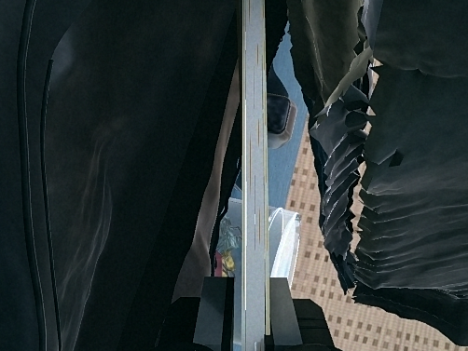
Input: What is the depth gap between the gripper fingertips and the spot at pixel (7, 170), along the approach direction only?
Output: About 0.008 m
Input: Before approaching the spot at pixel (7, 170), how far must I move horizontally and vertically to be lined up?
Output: Left 0.051 m / up 0.034 m
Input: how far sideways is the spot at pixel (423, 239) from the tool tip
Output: Right 0.063 m
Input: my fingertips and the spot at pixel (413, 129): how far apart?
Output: About 0.063 m
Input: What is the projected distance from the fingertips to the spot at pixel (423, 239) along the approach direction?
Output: About 0.089 m
